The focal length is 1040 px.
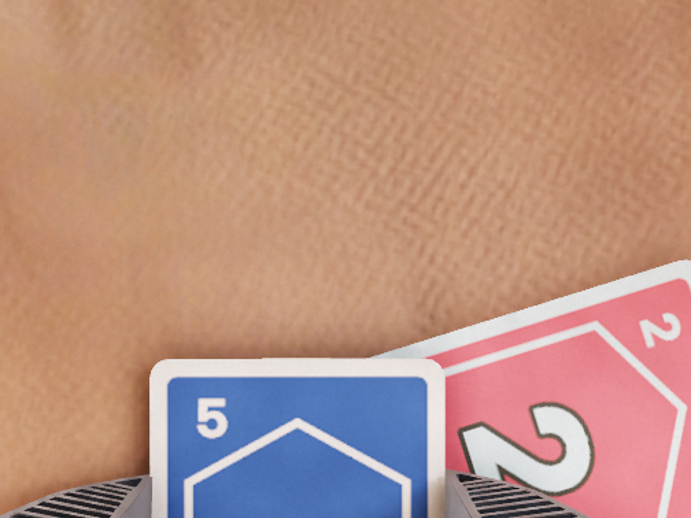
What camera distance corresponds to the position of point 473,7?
0.672 ft

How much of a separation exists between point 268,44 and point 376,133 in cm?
2.7

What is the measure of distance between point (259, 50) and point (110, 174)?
0.038 m

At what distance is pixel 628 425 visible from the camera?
0.196 metres

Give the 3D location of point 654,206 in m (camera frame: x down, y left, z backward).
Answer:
(-0.010, -0.060, -0.202)

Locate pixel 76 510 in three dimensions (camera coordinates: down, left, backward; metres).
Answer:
(0.041, 0.044, -0.169)

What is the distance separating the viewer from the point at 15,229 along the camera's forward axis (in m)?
0.201

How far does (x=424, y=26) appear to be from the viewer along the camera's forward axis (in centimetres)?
20.5

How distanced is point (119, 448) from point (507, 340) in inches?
3.04

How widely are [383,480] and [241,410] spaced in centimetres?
2.9

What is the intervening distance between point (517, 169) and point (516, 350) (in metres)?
0.035

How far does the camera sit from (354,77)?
0.204m

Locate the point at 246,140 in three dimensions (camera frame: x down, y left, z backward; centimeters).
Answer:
(-2.3, 1.9, -20.3)

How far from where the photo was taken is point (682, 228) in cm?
20.2

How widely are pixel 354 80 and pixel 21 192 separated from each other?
68 millimetres

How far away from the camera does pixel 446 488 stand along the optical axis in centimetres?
18.7

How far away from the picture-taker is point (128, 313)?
0.200 m

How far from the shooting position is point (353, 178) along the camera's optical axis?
0.664ft
